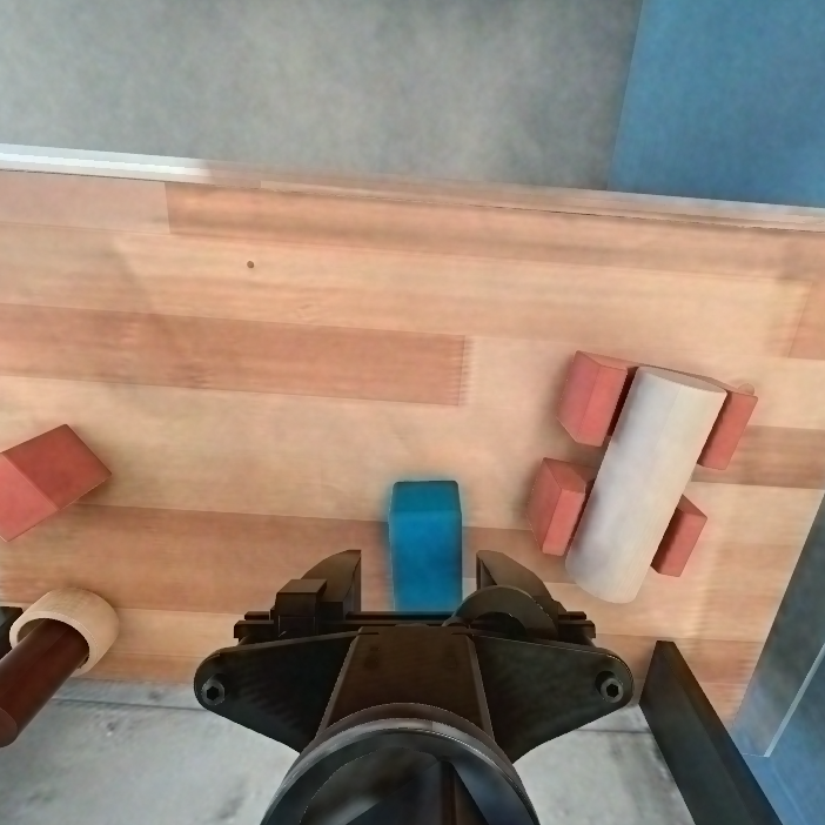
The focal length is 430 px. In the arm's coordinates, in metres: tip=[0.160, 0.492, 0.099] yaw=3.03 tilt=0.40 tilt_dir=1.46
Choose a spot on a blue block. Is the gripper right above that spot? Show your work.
Blue block: pixel (435, 565)
Where the gripper would land: (421, 564)
Offset right in the image ≈ 0.006 m
Offset up in the image ≈ 0.000 m
Image right, in the arm's axes = (cos(yaw), sin(yaw)) = (cos(3.03), sin(3.03)) = (-0.994, 0.111)
Image up, in the arm's axes = (-sin(yaw), cos(yaw)) = (-0.111, -0.994)
Move = offset right × image right + offset up × image up = 0.006 × (-0.994, 0.111) + 0.000 × (-0.111, -0.994) = (-0.006, 0.001) m
New position = tip + move = (0.160, 0.492) + (-0.006, 0.001) = (0.154, 0.493) m
Distance to move = √((-0.006)² + 0.001²) = 0.006 m
Lined up (within 0.02 m)? 0.006 < 0.02, so yes
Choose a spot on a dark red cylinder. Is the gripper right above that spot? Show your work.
Dark red cylinder: pixel (32, 676)
Where the gripper would land: (421, 564)
Offset right in the image ≈ -0.165 m
Offset up in the image ≈ -0.049 m
Image right, in the arm's axes = (cos(yaw), sin(yaw)) = (cos(3.03), sin(3.03)) = (-0.994, 0.111)
Image up, in the arm's axes = (-sin(yaw), cos(yaw)) = (-0.111, -0.994)
Move = offset right × image right + offset up × image up = -0.165 × (-0.994, 0.111) + (-0.049) × (-0.111, -0.994) = (0.169, 0.030) m
New position = tip + move = (0.160, 0.492) + (0.169, 0.030) = (0.329, 0.522) m
Distance to move = √(0.169² + 0.030²) = 0.172 m
Lined up (within 0.02 m)? 0.172 ≥ 0.02, so no
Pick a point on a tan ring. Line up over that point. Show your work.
Tan ring: pixel (71, 604)
Where the gripper would land: (421, 564)
Offset right in the image ≈ -0.166 m
Offset up in the image ≈ -0.037 m
Image right, in the arm's axes = (cos(yaw), sin(yaw)) = (cos(3.03), sin(3.03)) = (-0.994, 0.111)
Image up, in the arm's axes = (-sin(yaw), cos(yaw)) = (-0.111, -0.994)
Move = offset right × image right + offset up × image up = -0.166 × (-0.994, 0.111) + (-0.037) × (-0.111, -0.994) = (0.169, 0.018) m
New position = tip + move = (0.160, 0.492) + (0.169, 0.018) = (0.329, 0.510) m
Distance to move = √(0.169² + 0.018²) = 0.170 m
Lined up already (within 0.02 m)? 0.170 ≥ 0.02, so no
